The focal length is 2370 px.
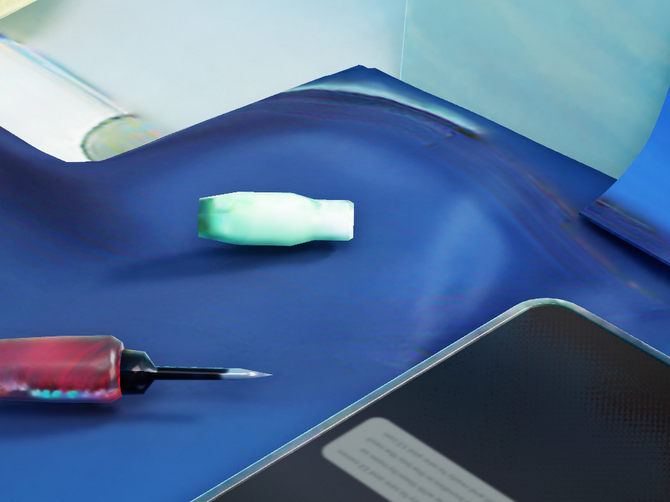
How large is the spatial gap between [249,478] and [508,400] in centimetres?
5.2

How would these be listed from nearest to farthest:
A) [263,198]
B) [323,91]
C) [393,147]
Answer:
[263,198]
[393,147]
[323,91]

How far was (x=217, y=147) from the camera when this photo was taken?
1.731ft

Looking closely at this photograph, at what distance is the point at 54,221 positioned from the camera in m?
0.501

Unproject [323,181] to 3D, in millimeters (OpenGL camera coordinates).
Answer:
(-3, 15, -508)

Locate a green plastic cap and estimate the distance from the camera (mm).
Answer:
(314, 218), 479 mm

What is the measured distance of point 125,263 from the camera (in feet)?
1.608

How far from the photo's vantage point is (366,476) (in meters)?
0.412

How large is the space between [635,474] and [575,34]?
0.166m

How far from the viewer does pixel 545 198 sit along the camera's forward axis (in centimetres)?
50.7

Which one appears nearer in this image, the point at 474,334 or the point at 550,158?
the point at 474,334

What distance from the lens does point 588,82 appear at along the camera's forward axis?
556 millimetres

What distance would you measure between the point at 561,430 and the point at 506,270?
0.231 ft

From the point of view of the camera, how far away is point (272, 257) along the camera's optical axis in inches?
19.08

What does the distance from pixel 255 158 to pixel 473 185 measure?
50 millimetres

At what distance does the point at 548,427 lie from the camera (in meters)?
0.424

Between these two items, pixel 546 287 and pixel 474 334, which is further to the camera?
pixel 546 287

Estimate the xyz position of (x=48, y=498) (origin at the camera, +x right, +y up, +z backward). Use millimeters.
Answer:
(-51, -44, -424)
